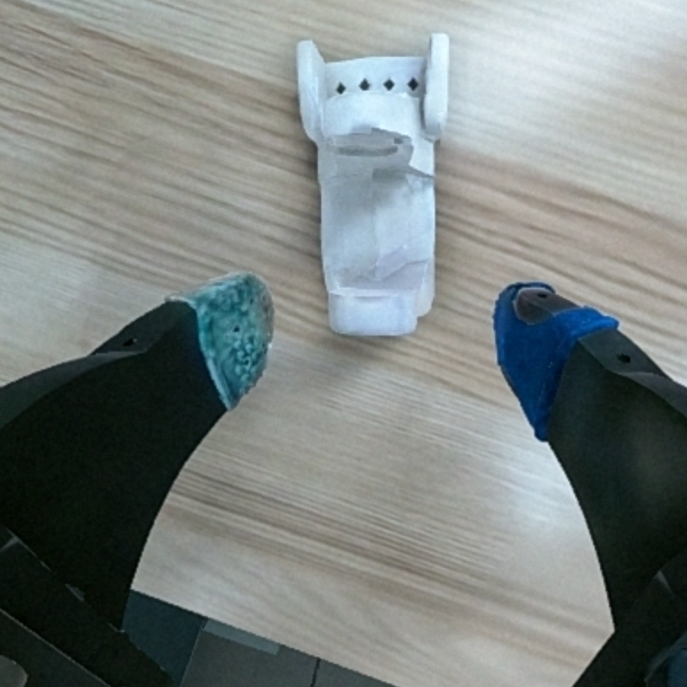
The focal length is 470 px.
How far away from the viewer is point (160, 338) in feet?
0.286

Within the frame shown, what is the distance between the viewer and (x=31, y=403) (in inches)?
2.58

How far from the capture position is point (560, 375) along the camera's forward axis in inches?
3.46

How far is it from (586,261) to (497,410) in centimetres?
6.1

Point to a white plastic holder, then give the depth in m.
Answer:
(379,151), 0.121 m

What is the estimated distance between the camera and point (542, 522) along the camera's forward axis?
175 millimetres

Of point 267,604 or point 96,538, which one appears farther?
point 267,604

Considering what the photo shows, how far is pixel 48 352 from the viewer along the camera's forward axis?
191 millimetres

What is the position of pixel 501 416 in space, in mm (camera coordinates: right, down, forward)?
(58, 26, 170)

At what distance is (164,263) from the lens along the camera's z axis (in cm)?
17.9

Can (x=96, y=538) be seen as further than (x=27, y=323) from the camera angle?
No

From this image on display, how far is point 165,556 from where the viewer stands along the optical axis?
199mm

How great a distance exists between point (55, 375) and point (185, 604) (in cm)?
16.5

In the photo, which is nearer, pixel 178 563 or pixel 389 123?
pixel 389 123

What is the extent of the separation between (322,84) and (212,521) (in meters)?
0.164

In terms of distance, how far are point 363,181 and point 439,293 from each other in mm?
50

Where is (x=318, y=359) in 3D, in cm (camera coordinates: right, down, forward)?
(-0.8, 0.5, 17.6)

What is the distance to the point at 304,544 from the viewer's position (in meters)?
0.190
